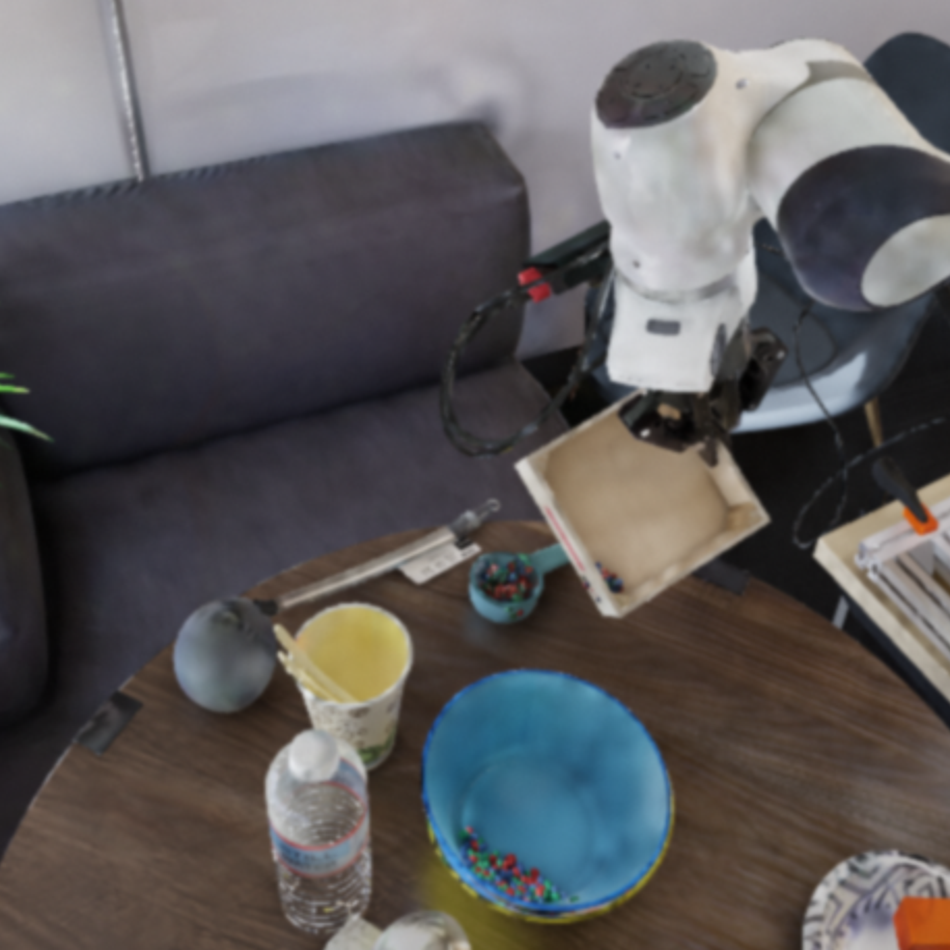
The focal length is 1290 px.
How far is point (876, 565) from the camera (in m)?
1.476
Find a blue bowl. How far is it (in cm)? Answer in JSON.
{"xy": [540, 791], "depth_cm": 94.8}
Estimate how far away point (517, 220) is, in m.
2.158
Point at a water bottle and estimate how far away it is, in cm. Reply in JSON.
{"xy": [308, 859], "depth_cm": 80.7}
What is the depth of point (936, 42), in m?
2.373
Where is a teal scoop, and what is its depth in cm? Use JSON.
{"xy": [484, 602], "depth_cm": 107.2}
